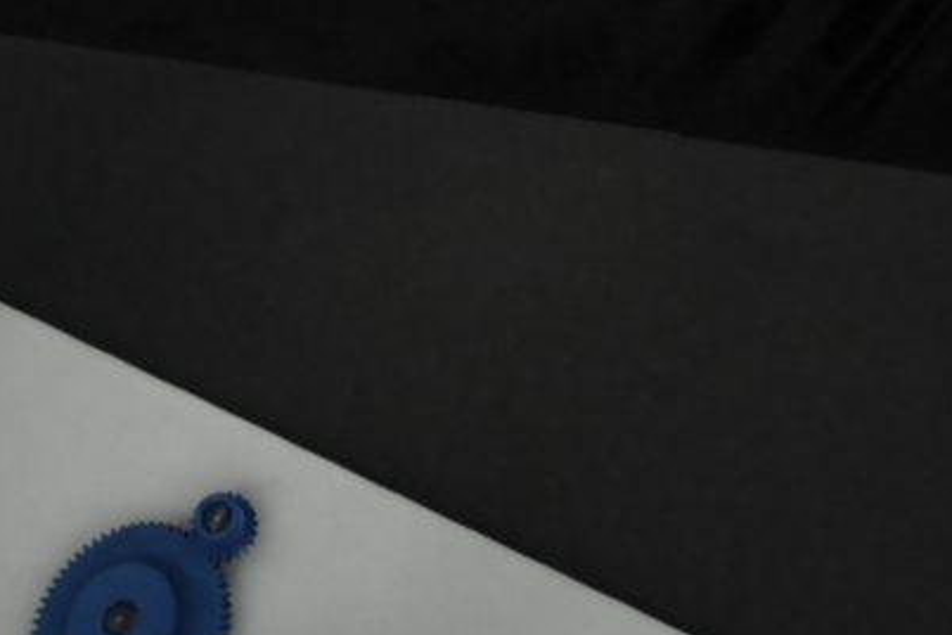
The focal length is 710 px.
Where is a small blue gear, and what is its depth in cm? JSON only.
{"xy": [233, 503], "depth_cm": 24.3}
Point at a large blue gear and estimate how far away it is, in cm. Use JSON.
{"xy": [138, 562], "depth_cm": 23.2}
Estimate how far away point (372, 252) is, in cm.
33.6
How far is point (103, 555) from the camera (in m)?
0.242
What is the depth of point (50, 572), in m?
0.248
